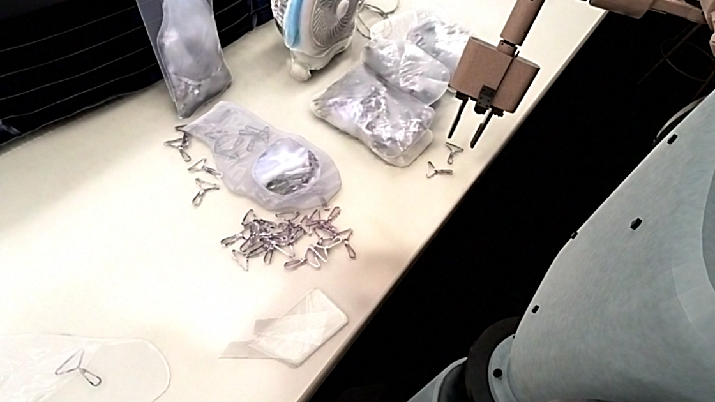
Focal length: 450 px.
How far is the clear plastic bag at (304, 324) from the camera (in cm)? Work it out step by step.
True size ≈ 13.1 cm
Edge pixels: (275, 352), (330, 301)
Size in the image = sqrt((330 - 275)^2 + (352 - 301)^2) = 75 px
Depth = focal length * true size / size in the image = 450 * 13.1 / 75 = 78.6 cm
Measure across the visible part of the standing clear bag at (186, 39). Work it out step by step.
True size ≈ 14.0 cm
Edge pixels: (153, 51), (216, 30)
Size in the image = sqrt((216 - 153)^2 + (51 - 30)^2) = 66 px
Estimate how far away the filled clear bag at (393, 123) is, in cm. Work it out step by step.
True size ≈ 25.5 cm
Edge pixels: (332, 84), (427, 146)
Size in the image = sqrt((427 - 332)^2 + (146 - 84)^2) = 113 px
Depth = focal length * true size / size in the image = 450 * 25.5 / 113 = 101.5 cm
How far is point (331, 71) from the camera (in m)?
1.114
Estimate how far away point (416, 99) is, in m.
1.030
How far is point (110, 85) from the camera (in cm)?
90.1
